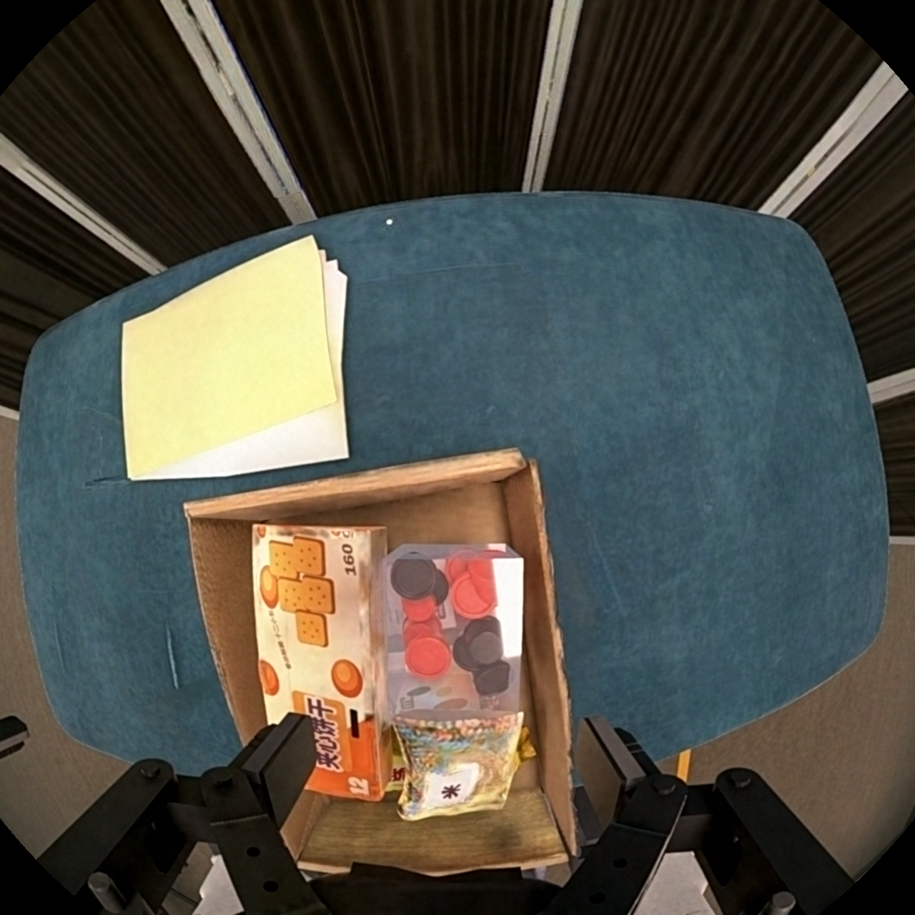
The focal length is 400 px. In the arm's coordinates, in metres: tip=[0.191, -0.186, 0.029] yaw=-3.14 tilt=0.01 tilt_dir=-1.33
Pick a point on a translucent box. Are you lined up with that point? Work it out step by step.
Translucent box: at (454, 631)
Going straight down, the gripper lands at: (450, 640)
Offset right in the picture ≈ 0.002 m
Offset up in the picture ≈ 0.006 m
Picture right, in the arm's axes = (cos(yaw), sin(yaw)) = (cos(-3.14), sin(-3.14)) = (-1.000, -0.002)
Picture up, in the arm's axes = (-sin(yaw), cos(yaw)) = (0.002, -1.000)
Move = offset right × picture right + offset up × picture up = 0.002 × (-1.000, -0.002) + 0.006 × (0.002, -1.000) = (-0.002, -0.006) m
Goal = tip + move = (0.191, -0.186) + (-0.002, -0.006) = (0.189, -0.192) m
Distance to move = √((-0.002)² + (-0.006)²) = 0.006 m
Lined up (within 0.02 m)? 0.006 < 0.02, so yes
